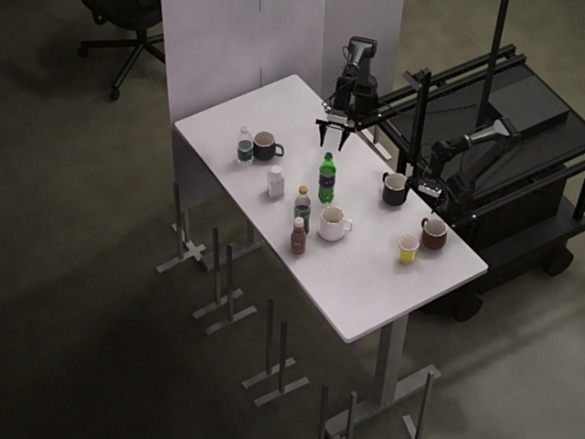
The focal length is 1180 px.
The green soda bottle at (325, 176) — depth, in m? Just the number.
4.22
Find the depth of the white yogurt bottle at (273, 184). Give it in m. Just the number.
4.31
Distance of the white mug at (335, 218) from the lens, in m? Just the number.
4.27
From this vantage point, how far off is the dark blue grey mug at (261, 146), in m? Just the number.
4.42
